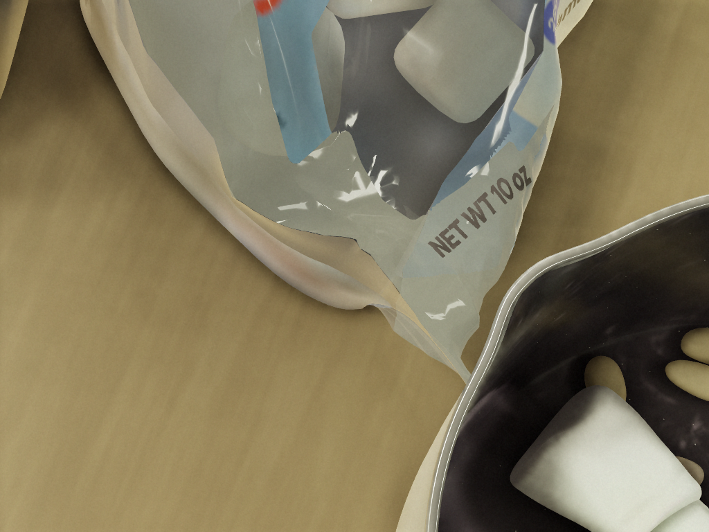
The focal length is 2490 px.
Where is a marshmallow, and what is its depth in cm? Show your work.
Position in the image: (597, 456)
Edges: (571, 520), (652, 428)
Span in the image = √((652 - 571)² + (520 - 428)²) = 123 px
Real span ≈ 2.6 cm
Distance = focal length · real span / span in the image = 2490 · 2.6 / 123 = 52.6 cm
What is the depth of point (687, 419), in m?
0.570
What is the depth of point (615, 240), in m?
0.499
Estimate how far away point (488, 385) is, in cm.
54.3
